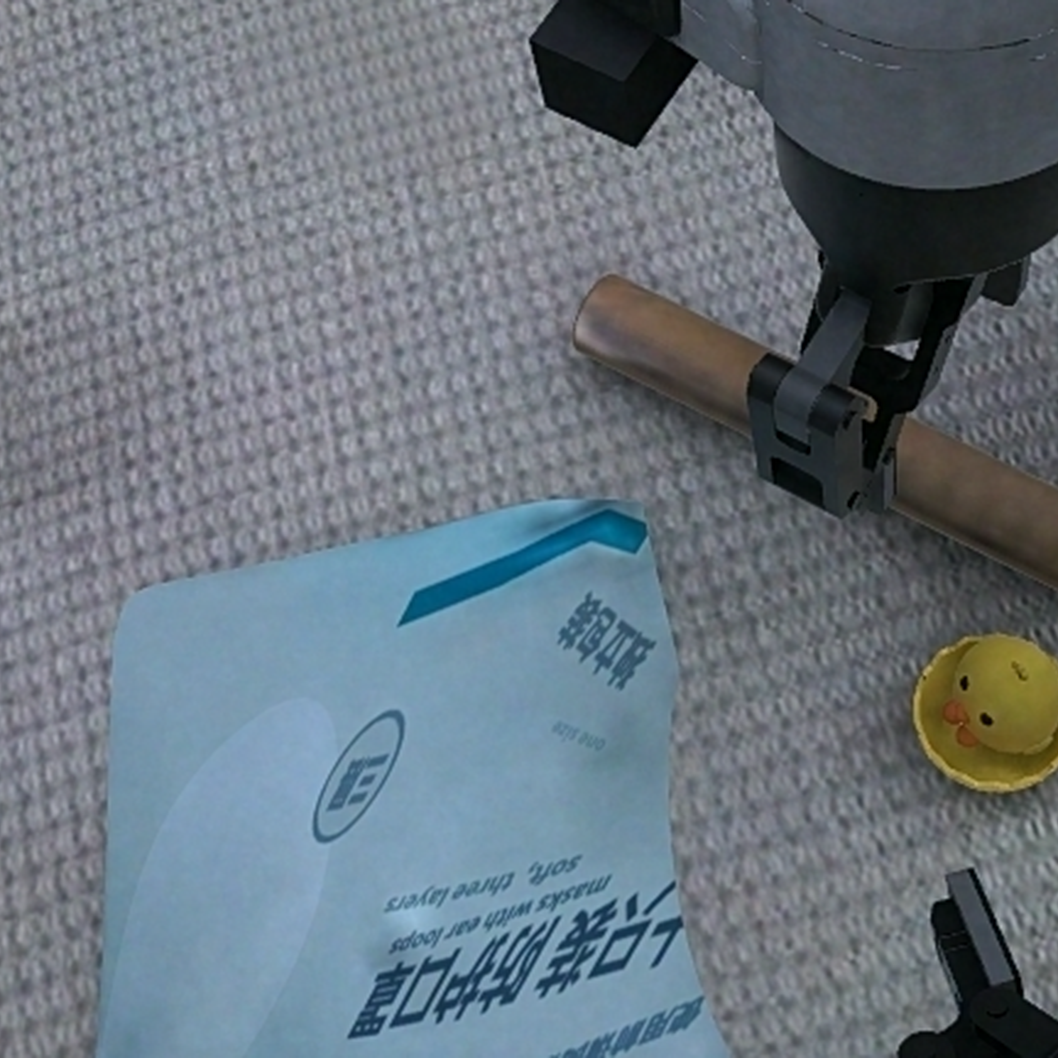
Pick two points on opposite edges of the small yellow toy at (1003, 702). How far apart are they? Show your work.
True size ≈ 3.4 cm
Opposite edges: (996, 751), (1013, 637)
Apparent size = sqrt((1013 - 996)^2 + (751 - 637)^2) = 115 px
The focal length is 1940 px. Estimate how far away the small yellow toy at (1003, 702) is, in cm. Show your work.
Depth = focal length * true size / apparent size = 1940 * 3.4 / 115 = 57.4 cm
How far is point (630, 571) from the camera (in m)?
0.622
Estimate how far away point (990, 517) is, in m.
0.586
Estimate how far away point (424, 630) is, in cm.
61.8
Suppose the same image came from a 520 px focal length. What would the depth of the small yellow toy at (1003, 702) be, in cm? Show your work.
Depth = focal length * true size / apparent size = 520 * 3.4 / 115 = 15.4 cm
